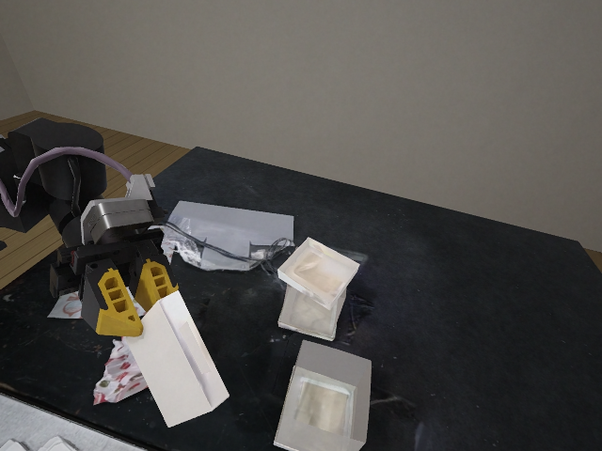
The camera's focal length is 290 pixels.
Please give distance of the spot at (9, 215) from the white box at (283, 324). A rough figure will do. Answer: 39 centimetres
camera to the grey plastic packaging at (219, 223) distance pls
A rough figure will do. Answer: 70 centimetres
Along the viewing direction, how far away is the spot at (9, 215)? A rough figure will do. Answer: 31 centimetres
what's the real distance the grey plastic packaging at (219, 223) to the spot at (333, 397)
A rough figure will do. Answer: 45 centimetres
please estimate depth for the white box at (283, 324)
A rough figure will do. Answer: 51 centimetres
